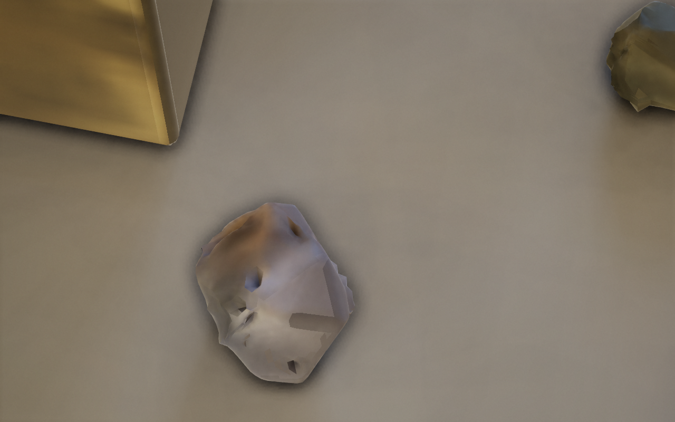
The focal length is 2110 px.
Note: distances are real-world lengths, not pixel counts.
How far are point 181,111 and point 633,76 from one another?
0.353 ft

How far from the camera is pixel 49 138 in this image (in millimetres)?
508

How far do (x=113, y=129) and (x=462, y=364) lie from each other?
0.10 m

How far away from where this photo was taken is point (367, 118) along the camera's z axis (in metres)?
0.51

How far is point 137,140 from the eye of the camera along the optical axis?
50.9cm

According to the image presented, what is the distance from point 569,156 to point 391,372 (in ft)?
0.23

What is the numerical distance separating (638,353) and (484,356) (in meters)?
0.04

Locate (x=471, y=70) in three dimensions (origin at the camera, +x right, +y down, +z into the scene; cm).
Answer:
(3.3, -3.5, 51.8)

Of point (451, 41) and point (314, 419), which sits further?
point (451, 41)

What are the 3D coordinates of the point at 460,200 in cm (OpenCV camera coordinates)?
(2.9, -0.2, 50.7)

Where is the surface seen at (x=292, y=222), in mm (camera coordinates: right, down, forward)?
(-10, 3, 474)

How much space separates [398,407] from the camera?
0.49 metres

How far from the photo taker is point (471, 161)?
1.675ft

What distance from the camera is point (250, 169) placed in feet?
1.67

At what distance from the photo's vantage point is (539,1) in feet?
1.72

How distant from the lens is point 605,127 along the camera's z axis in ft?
1.69

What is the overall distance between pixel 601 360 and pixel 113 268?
117 mm

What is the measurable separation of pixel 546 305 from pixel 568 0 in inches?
3.14

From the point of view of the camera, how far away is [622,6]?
526mm
